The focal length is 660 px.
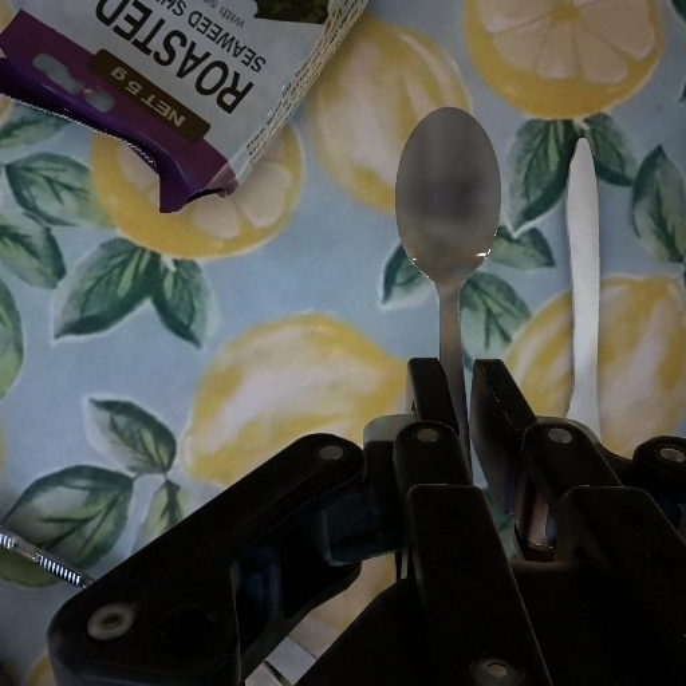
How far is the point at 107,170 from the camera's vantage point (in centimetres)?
24.5

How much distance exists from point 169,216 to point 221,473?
9.7 cm

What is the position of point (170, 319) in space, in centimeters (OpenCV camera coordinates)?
(-6.4, -0.9, 24.3)

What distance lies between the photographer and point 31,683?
0.233 m

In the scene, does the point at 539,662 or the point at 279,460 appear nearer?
the point at 539,662

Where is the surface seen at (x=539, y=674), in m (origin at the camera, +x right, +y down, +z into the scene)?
(0.021, 0.035, 0.069)

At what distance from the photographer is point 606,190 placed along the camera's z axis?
25.3cm

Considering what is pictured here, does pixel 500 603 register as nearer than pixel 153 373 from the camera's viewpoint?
Yes

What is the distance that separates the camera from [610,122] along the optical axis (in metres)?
0.255

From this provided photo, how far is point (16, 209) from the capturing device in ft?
0.795

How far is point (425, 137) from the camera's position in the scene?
18.1cm

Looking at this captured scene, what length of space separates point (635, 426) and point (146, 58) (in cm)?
21.7

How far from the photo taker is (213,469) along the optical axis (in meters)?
0.241

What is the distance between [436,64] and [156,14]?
0.104 meters

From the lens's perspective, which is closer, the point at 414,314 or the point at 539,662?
the point at 539,662

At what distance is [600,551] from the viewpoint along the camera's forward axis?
0.292 feet

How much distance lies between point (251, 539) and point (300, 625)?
0.161 meters
